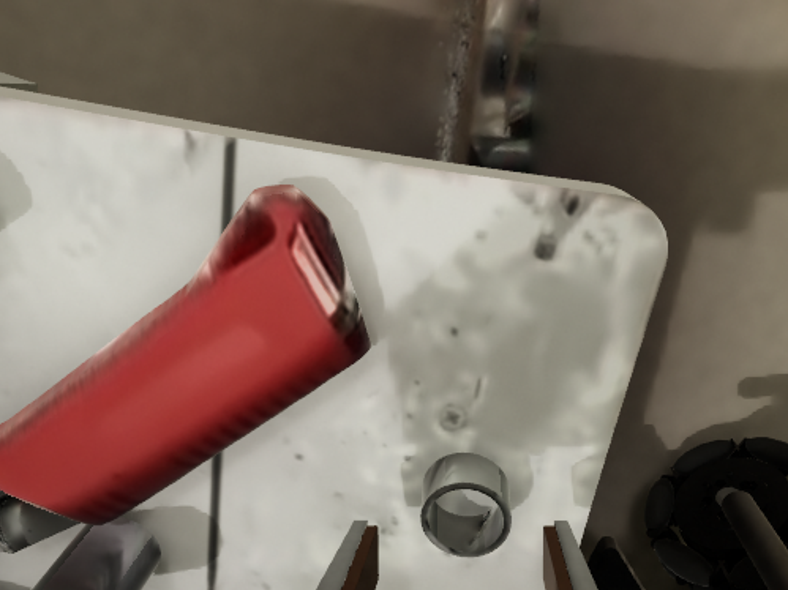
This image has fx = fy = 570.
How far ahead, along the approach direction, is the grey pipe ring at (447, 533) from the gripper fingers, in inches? About 0.5 inches along the axis.
